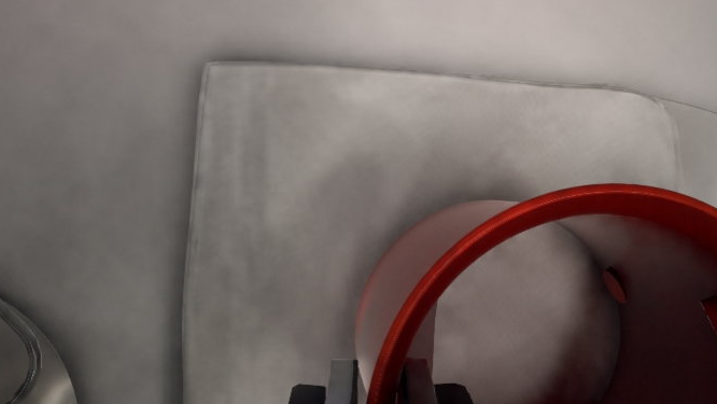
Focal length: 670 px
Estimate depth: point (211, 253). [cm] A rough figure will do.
The depth is 19 centimetres.
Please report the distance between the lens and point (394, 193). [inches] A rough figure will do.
It's about 8 inches away.
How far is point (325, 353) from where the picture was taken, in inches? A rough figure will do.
About 8 inches.
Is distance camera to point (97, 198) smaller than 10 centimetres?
No
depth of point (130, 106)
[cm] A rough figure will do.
Somewhere near 19 centimetres.
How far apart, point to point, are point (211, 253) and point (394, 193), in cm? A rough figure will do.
About 5 centimetres, straight-line.
